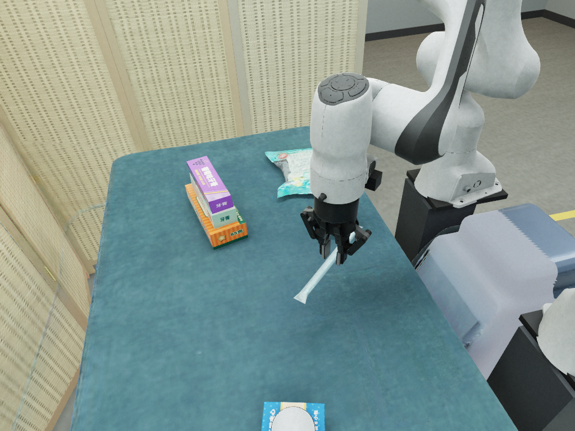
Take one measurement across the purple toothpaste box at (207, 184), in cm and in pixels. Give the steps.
Physical size: about 5.8 cm
Opposite edges: (199, 190), (220, 178)
Size in the image = sqrt((220 - 199)^2 + (190 - 178)^2) = 24 px
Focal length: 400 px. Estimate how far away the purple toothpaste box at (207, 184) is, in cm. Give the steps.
Distance = focal length * physical size / size in the image = 400 * 5.8 / 24 = 96.7 cm
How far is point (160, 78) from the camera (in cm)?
150.3
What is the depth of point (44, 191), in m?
1.69
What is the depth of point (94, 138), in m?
1.60
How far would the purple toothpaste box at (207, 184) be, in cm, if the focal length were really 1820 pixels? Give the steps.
Distance = focal length * physical size / size in the image = 1820 * 5.8 / 24 = 439.8 cm
